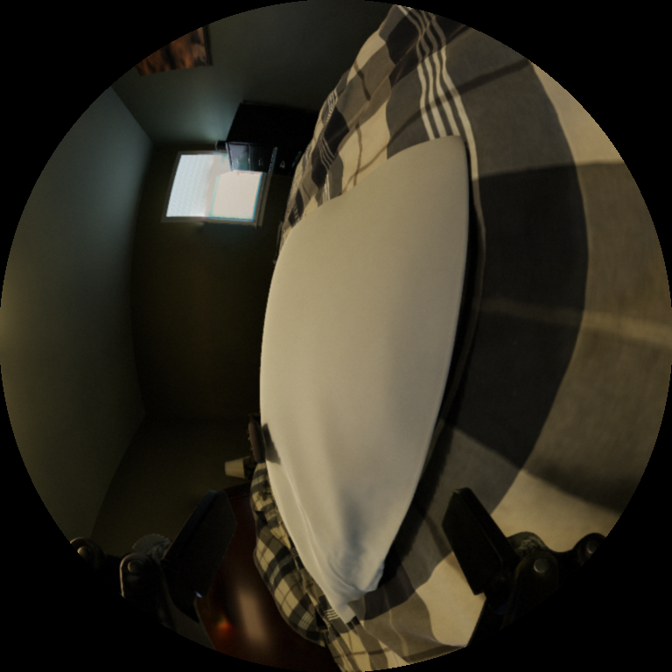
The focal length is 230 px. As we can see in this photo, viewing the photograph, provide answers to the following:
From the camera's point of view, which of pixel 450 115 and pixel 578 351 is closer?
pixel 578 351

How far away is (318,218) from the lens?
19.9 centimetres

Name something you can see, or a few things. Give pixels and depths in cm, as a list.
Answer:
- white pillow (345, 419): 14.3 cm
- plaid pillow (293, 593): 51.0 cm

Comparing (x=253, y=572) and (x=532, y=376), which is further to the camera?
(x=253, y=572)

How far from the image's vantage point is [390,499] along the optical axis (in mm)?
129

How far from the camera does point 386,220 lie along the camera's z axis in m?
0.130

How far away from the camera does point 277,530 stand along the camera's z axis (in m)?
0.820

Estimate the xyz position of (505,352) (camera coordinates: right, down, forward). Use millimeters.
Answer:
(87, 8, 97)

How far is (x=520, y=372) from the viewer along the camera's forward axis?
0.087 m

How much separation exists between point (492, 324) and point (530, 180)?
0.083m

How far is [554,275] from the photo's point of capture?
0.073 meters

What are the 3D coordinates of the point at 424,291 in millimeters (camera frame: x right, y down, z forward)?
(48, -24, 118)

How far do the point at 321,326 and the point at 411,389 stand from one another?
75 millimetres

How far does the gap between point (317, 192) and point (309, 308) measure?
0.405m

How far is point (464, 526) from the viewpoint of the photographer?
0.049 meters

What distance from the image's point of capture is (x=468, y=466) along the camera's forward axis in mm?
106

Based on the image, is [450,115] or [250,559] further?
[250,559]

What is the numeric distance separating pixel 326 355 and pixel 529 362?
12.2 cm
